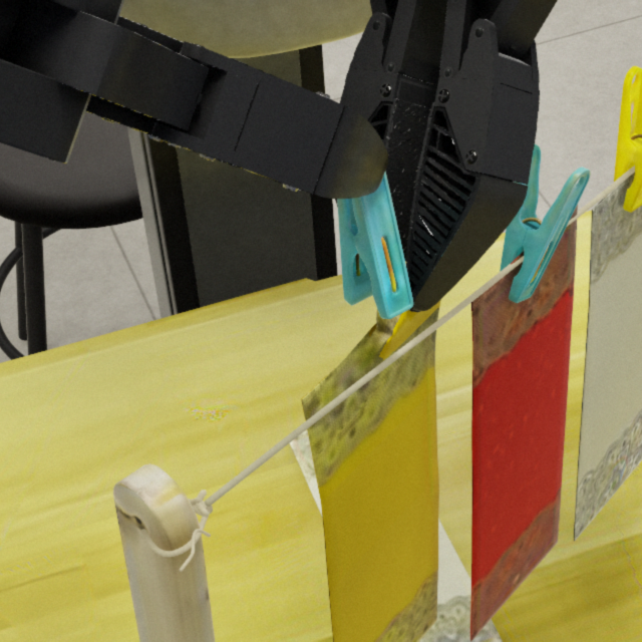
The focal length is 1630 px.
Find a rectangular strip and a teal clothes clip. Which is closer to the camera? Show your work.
Rectangular strip: pixel (630, 324), depth ≈ 72.6 cm
Teal clothes clip: pixel (366, 225), depth ≈ 51.5 cm
Depths: 51.5 < 72.6
Closer to the camera: teal clothes clip
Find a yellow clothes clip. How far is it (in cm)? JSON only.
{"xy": [634, 142], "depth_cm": 65.2}
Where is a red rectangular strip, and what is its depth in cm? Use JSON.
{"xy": [507, 413], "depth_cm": 65.3}
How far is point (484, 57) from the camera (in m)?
0.530
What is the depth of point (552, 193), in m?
2.426
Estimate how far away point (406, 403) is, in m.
0.594
